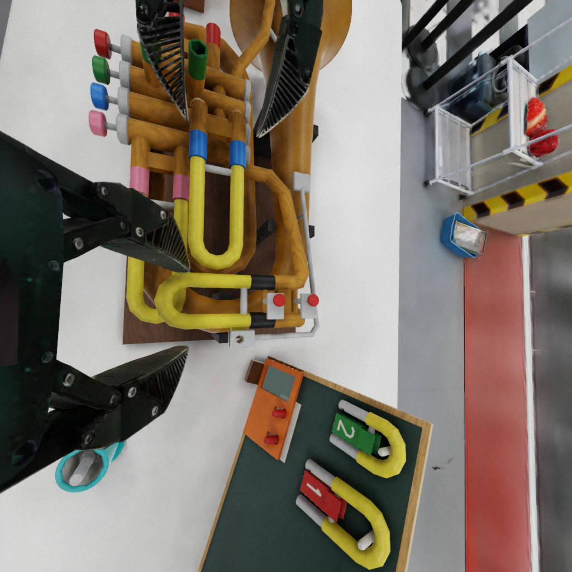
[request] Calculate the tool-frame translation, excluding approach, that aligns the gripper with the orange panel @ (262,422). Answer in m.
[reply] It's 0.035 metres right and 0.148 metres down in the gripper's frame.
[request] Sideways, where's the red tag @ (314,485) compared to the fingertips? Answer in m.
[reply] 0.101 metres right, roughly.
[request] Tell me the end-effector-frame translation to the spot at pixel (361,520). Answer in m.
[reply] The TCP reaches the spot at pixel (361,520) after a tool-frame translation of 0.142 metres right, 0.189 metres down and 0.054 metres forward.
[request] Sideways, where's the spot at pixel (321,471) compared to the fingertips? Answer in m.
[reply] 0.108 metres right, roughly.
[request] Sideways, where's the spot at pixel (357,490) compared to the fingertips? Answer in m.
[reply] 0.141 metres right, roughly.
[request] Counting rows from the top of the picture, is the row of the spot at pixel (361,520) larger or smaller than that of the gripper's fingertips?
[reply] The row number is larger for the spot at pixel (361,520).
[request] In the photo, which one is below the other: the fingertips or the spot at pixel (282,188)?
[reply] In the photo, the fingertips are below the spot at pixel (282,188).
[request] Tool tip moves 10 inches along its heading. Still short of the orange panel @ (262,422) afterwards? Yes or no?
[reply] no
